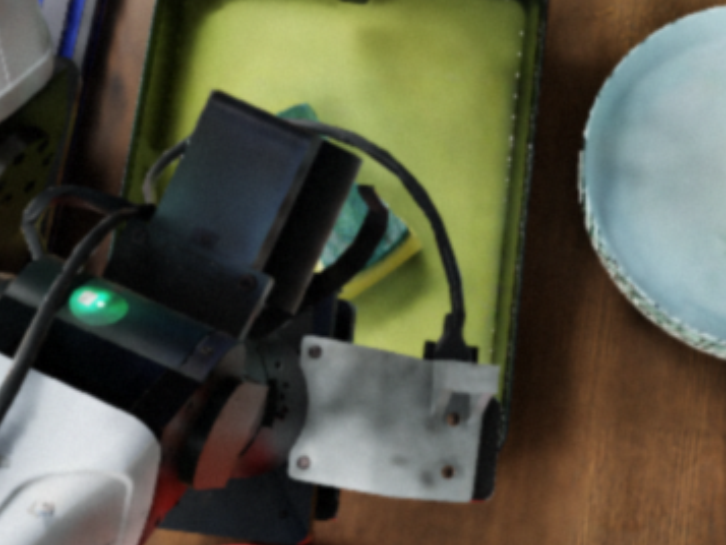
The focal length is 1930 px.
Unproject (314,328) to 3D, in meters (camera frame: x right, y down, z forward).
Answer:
(-0.018, 0.021, 0.737)

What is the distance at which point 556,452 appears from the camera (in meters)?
0.884

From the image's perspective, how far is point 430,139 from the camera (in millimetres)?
930

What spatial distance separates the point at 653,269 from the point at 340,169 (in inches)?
11.37

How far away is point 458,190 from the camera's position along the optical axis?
3.018 feet

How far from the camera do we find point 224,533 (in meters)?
0.737

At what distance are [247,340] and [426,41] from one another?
1.026ft

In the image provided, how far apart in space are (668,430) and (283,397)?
0.850 feet

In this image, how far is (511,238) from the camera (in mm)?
892

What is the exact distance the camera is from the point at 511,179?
3.011 feet

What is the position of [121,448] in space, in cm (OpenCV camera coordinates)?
(-6.5, 4.8, 53.1)

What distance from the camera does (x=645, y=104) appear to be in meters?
0.930

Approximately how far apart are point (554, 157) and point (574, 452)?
15.0 cm

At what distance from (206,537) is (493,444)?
18.9cm

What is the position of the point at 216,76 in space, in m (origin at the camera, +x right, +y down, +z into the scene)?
(-0.071, -0.095, 0.942)

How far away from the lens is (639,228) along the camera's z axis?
0.904 meters

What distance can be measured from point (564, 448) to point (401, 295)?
0.339ft

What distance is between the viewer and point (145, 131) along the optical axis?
90.5cm
